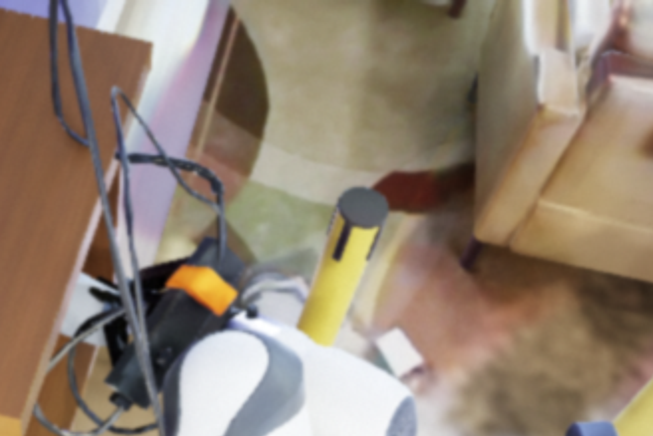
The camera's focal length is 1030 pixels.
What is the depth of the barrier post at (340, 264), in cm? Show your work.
Real size ≈ 6.5 cm
Opposite edges: (320, 257), (362, 273)
Apparent size = sqrt((362 - 320)^2 + (273 - 257)^2) = 45 px
Distance from the camera = focal length * real size / apparent size = 1030 * 6.5 / 45 = 148.8 cm
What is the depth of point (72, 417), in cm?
109.6
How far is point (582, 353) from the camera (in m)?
2.560
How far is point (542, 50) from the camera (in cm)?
228.2
